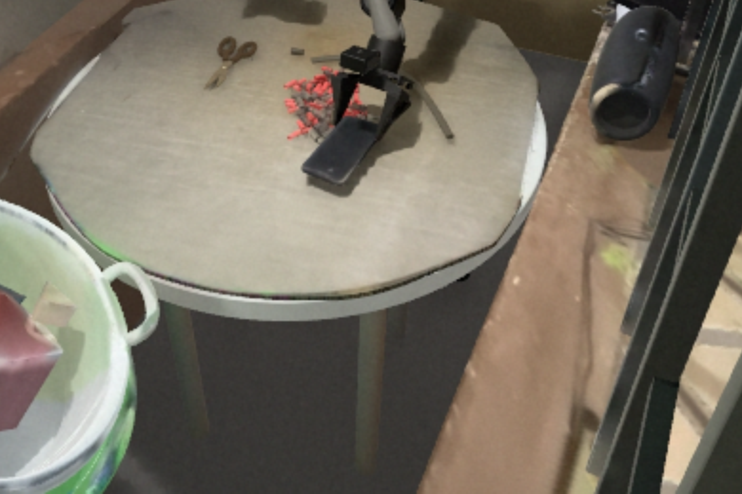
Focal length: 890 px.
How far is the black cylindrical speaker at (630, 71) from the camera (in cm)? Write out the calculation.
True size ≈ 9.5 cm
Endpoints: (597, 62), (672, 83)
Size in pixels = √((672 - 597)² + (83 - 62)²) = 78 px
Distance from the camera = focal length · true size / size in pixels = 890 · 9.5 / 78 = 108.4 cm
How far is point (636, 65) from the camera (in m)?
1.11
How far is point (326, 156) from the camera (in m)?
1.31
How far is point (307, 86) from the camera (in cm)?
147.2
